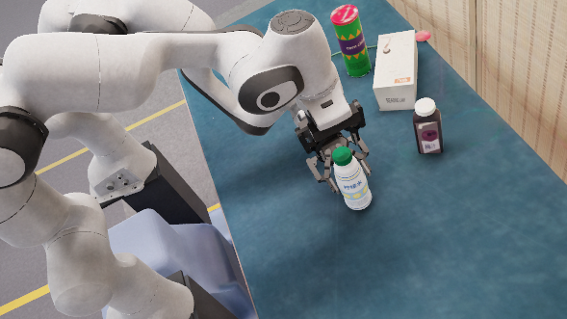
How far is the green chips can at (347,38) beyond the white bottle at (353,183) as seen from the camera? 23.8 cm
How far is the dark brown bottle at (426,142) beyond pixel (32,45) as seen from the camera? 53.5 cm
How far is pixel (182,100) beyond pixel (449,169) as seen from the camera? 167.6 cm
How far is pixel (322,166) beyond pixel (509,275) as seen from the camera? 31.0 cm
Has the white box at (402,90) got more than 60 cm of space between it and the camera? yes
